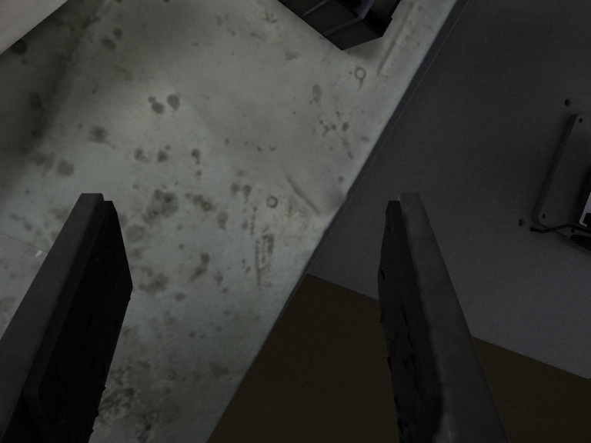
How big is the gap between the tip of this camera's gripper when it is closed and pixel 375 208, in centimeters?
67.3

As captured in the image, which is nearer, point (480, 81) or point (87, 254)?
point (87, 254)

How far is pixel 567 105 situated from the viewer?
34.60 inches

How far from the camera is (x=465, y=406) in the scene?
0.079 meters

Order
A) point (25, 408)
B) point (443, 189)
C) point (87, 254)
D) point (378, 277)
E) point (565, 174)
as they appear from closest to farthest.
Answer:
point (25, 408) < point (87, 254) < point (378, 277) < point (443, 189) < point (565, 174)

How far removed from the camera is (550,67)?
0.858 m

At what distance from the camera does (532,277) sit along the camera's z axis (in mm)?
890

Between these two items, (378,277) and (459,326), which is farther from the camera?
(378,277)

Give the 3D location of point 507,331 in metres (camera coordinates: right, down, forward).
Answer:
(0.310, 0.161, 0.886)

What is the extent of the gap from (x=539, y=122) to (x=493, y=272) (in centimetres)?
22.3

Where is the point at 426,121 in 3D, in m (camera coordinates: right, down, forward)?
(0.173, -0.132, 0.797)

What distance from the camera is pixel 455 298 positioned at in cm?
9.4

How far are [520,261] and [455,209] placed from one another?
14.0 cm

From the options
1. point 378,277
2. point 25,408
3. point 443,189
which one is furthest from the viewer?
point 443,189

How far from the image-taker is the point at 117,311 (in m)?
0.118

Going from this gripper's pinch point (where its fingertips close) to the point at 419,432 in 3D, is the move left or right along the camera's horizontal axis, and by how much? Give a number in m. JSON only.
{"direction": "right", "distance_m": 0.026}

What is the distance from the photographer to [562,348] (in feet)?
3.043

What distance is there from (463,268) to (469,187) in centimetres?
11.3

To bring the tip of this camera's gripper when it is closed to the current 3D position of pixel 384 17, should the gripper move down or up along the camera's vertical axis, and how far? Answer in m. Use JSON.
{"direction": "up", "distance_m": 0.116}

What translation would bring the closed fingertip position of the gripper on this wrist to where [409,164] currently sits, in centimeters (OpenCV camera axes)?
(15.8, -8.0, 67.2)

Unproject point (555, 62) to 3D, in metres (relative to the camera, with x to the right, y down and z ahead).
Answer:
(0.369, -0.226, 0.860)

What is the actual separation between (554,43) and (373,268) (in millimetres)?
413

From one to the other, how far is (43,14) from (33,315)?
0.249 m

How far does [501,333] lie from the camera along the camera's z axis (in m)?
0.882

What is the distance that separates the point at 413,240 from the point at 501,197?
79.7 centimetres

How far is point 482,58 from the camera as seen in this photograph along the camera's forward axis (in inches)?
32.13
